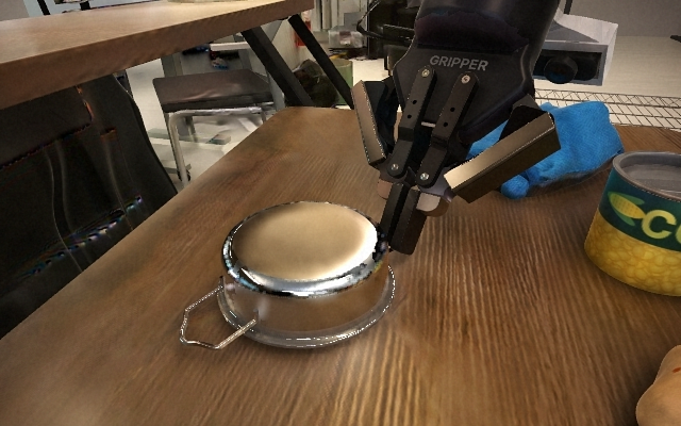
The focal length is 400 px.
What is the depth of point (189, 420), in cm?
16.3
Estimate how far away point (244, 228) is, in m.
0.220
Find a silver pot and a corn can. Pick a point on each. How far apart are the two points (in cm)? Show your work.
Silver pot: pixel (328, 257), depth ≈ 19.7 cm
Corn can: pixel (617, 240), depth ≈ 22.3 cm
Difference across the image ≈ 15.9 cm
Depth difference = 22.3 - 19.7 = 2.6 cm
Straight-line distance = sqrt(difference across the image^2 + depth difference^2) = sqrt(15.9^2 + 2.6^2) = 16.1 cm
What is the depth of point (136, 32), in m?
0.198
